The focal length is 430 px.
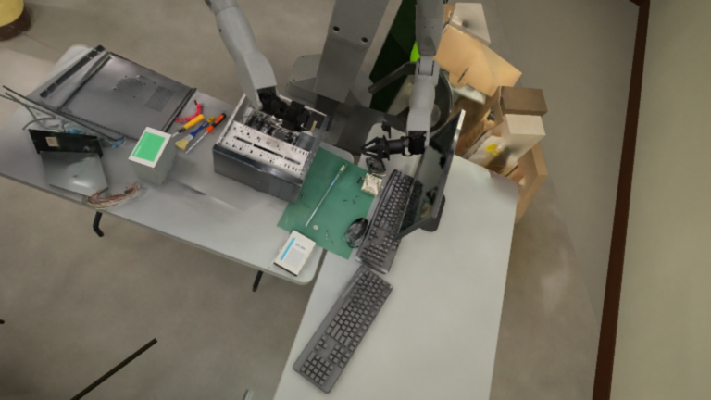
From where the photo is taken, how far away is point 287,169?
5.112 ft

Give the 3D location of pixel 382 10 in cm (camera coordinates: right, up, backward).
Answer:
(10.1, 69.8, -158.3)

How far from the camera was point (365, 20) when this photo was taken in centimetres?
164.0

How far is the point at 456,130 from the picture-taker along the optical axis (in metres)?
1.580

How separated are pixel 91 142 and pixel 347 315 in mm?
1139

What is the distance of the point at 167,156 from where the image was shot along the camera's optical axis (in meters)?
1.551

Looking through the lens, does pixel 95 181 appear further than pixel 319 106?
No

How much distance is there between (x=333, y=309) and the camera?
1.571 meters

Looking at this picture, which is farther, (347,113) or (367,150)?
(347,113)

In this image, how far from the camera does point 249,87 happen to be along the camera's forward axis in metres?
1.391

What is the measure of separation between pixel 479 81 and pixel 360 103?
25.76 inches

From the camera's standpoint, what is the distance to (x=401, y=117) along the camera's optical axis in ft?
7.786

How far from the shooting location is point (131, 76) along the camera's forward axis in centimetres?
172.3

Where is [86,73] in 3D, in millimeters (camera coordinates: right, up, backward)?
(-1055, 496, -1684)

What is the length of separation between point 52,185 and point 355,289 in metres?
1.120

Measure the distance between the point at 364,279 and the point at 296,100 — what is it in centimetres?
129.0
